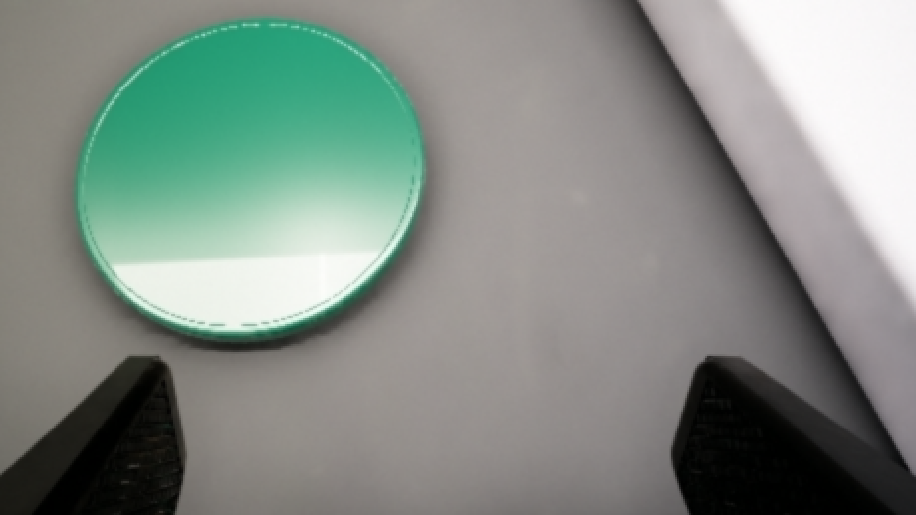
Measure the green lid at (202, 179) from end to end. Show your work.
True span ~ 8.5 cm
Opposite edges: (76, 179), (423, 179)
Span in pixels = 423 - 76 = 347 px
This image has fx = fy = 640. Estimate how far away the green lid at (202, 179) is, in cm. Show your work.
Depth = focal length * true span / span in pixels = 640 * 8.5 / 347 = 15.7 cm
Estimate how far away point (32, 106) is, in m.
0.174
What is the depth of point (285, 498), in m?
0.136
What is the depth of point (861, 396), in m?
0.137
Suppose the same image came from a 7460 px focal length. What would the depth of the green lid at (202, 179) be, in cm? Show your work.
Depth = focal length * true span / span in pixels = 7460 * 8.5 / 347 = 182.7 cm
